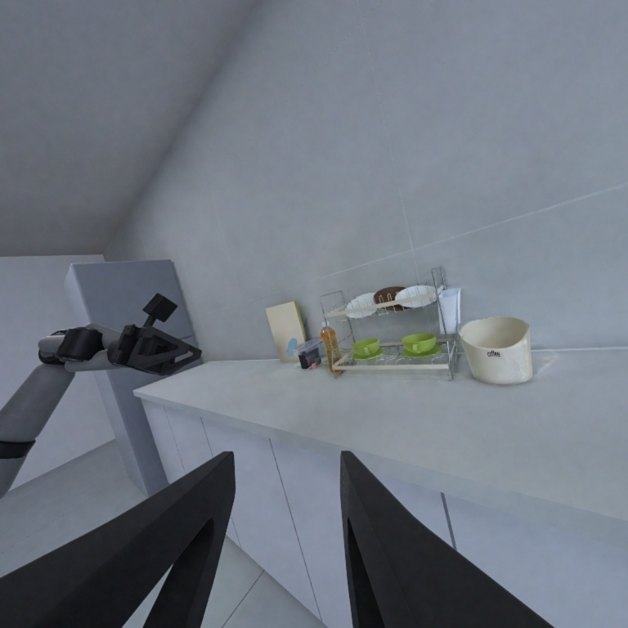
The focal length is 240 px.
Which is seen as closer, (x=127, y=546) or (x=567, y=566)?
(x=127, y=546)

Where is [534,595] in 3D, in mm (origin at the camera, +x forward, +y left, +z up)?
(374, -346, -443)

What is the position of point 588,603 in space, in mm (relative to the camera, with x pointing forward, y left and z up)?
(333, -384, -405)

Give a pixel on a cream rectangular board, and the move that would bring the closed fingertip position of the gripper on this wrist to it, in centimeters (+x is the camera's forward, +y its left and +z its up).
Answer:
(283,329), offset (127.4, 16.5, -4.0)

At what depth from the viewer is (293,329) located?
4.250 feet

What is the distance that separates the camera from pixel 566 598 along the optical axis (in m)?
0.348

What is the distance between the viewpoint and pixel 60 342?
1.285ft

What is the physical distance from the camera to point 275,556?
925mm

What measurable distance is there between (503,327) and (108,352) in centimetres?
92.7

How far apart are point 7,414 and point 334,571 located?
2.855 feet

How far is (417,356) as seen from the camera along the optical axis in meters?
0.780

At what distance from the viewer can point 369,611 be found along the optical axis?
4.5 cm

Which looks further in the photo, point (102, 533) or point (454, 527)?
point (454, 527)

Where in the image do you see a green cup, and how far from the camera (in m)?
[421, 343], 0.761 m

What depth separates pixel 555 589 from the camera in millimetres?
354

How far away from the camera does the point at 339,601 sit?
716 mm

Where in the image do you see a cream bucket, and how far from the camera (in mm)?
[503,343], 682 mm

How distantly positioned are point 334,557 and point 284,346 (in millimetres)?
885

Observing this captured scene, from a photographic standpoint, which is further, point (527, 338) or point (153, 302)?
point (527, 338)

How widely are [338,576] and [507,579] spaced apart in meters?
0.508
